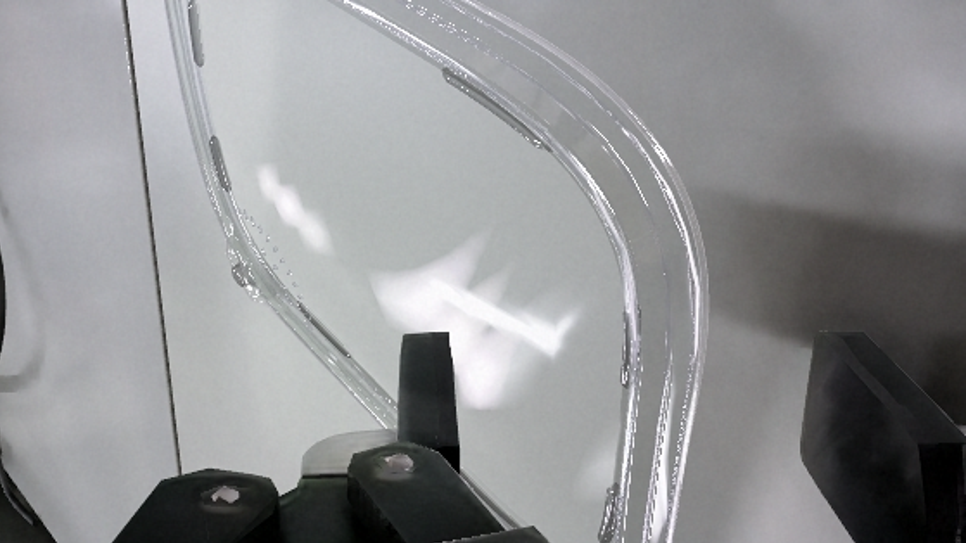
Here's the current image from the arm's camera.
Give the two-axis move, ignoring depth, that centers the gripper on point <747, 121>. Answer in centimetres. No need to be exact. Answer: 2 cm to the right and 3 cm up
From the fingertips, how far forward (along the gripper axis) is point <94, 282>, in centimetres? No need to be exact. Answer: 33 cm
Advance the TCP 1 cm along its approach direction: would it remain short of point <747, 121>? (yes/no) Answer: Yes
